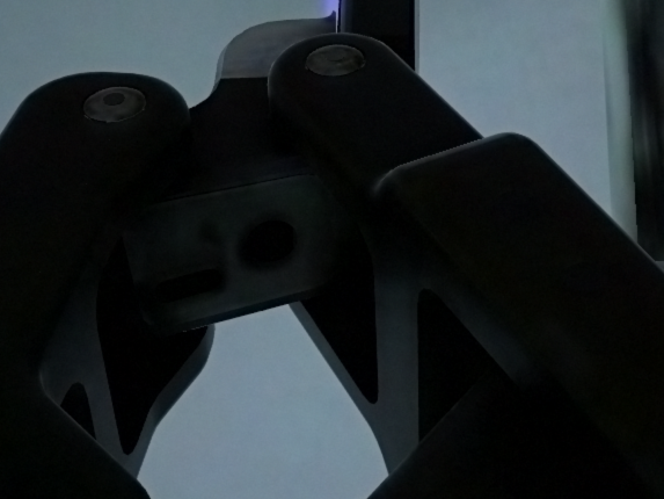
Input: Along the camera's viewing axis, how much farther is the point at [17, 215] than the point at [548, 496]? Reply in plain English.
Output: 2.0 cm farther.
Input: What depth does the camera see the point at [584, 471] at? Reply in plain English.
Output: 8.5 cm, roughly.
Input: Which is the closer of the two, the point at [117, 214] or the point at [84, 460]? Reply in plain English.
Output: The point at [84, 460] is nearer.
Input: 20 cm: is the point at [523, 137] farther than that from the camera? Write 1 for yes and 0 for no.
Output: 0
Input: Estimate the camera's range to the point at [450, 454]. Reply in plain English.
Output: About 8.7 cm from the camera.
